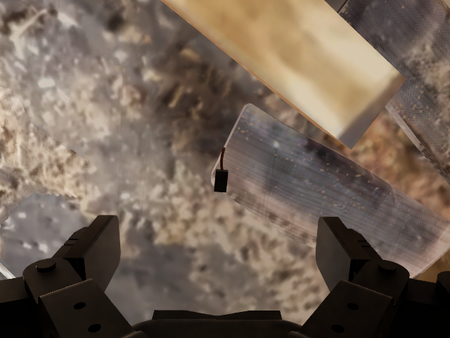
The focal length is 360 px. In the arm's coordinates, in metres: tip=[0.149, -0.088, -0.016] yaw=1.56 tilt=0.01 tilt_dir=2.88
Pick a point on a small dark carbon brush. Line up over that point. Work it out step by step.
Small dark carbon brush: pixel (222, 186)
Going straight down, the gripper lands at: (219, 179)
Error right in the image ≈ 0.002 m
Error up in the image ≈ -0.005 m
Image right, in the arm's axes = (cos(yaw), sin(yaw)) = (cos(1.56), sin(1.56)) = (0.011, 1.000)
Image up, in the arm's axes = (-sin(yaw), cos(yaw)) = (-1.000, 0.011)
Move = error right × image right + error up × image up = 0.002 × (0.011, 1.000) + (-0.005) × (-1.000, 0.011) = (0.005, 0.002) m
New position = tip + move = (0.149, -0.088) + (0.005, 0.002) = (0.154, -0.086) m
Length of the move = √(0.005² + 0.002²) = 0.005 m
Already lined up (within 0.02 m)? 0.005 < 0.02, so yes
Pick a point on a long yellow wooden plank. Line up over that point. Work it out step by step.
Long yellow wooden plank: pixel (341, 67)
Going straight down, the gripper lands at: (219, 179)
Error right in the image ≈ 0.053 m
Error up in the image ≈ 0.069 m
Image right, in the arm's axes = (cos(yaw), sin(yaw)) = (cos(1.56), sin(1.56)) = (0.011, 1.000)
Image up, in the arm's axes = (-sin(yaw), cos(yaw)) = (-1.000, 0.011)
Move = error right × image right + error up × image up = 0.053 × (0.011, 1.000) + 0.069 × (-1.000, 0.011) = (-0.068, 0.054) m
New position = tip + move = (0.149, -0.088) + (-0.068, 0.054) = (0.081, -0.034) m
Length of the move = √((-0.068)² + 0.054²) = 0.087 m
Already lined up (within 0.02 m)? 0.087 ≥ 0.02, so no
